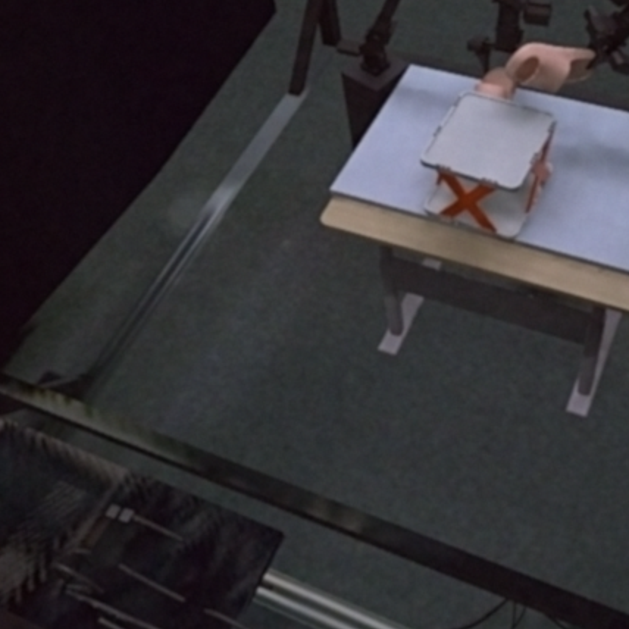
Determine the physical width of the peach slipper at (560, 68). I need it in feet. Digits only.
0.3
